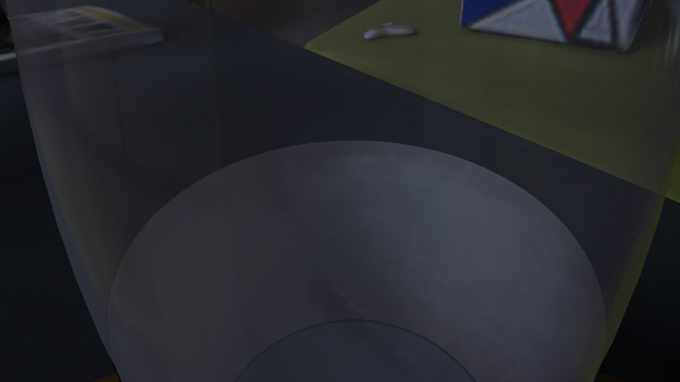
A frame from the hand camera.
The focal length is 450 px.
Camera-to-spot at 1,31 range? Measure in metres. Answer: 0.524 meters
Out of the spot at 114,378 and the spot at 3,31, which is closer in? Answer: the spot at 114,378
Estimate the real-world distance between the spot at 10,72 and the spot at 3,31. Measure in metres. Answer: 0.056 meters
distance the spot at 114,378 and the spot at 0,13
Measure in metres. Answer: 0.616 meters
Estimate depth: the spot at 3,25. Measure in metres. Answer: 0.527 meters
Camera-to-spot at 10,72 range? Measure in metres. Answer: 0.514 meters
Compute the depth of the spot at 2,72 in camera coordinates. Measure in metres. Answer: 0.509 meters
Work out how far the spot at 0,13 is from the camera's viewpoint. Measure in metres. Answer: 0.526 meters
